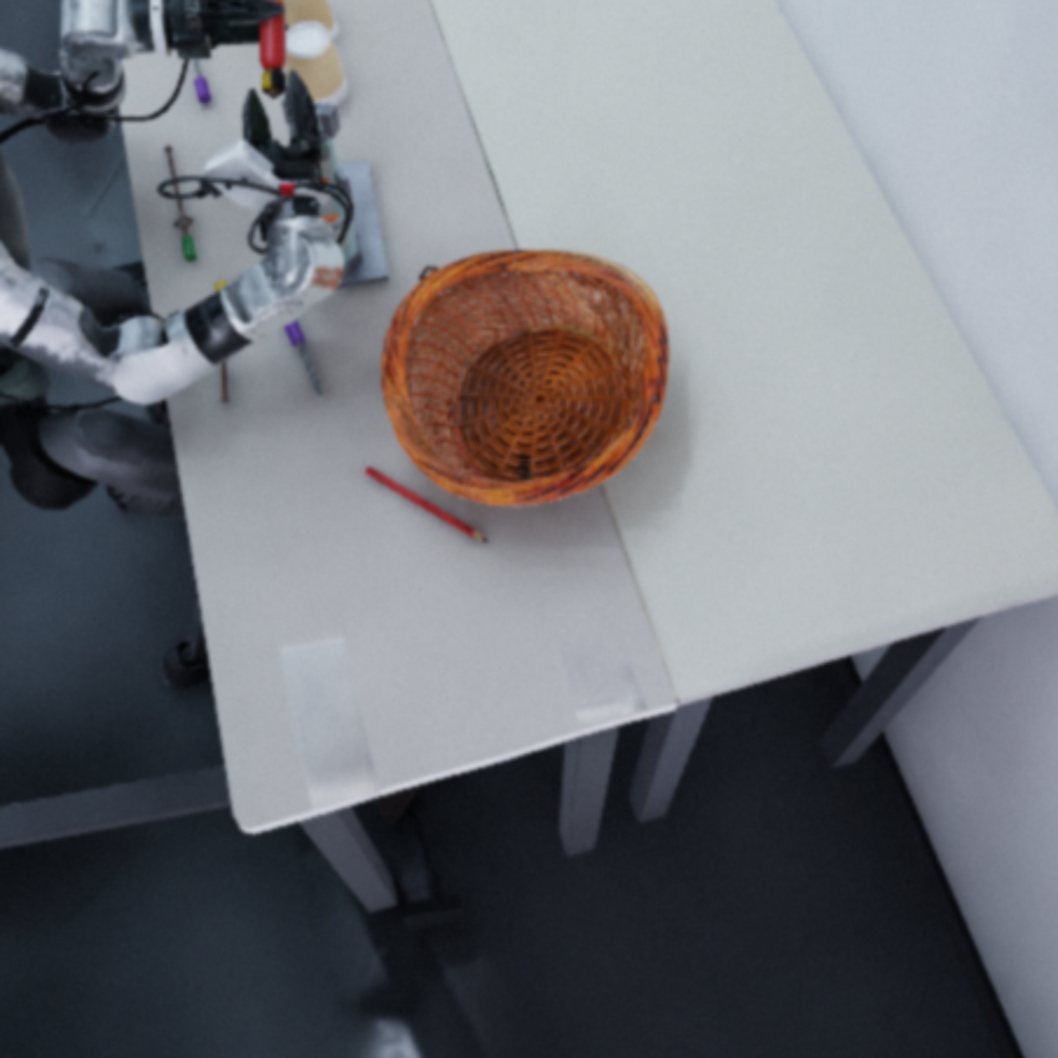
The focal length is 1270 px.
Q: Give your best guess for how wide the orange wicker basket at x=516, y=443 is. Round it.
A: around 0.3 m
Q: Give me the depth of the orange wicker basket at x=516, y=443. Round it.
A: around 1.2 m
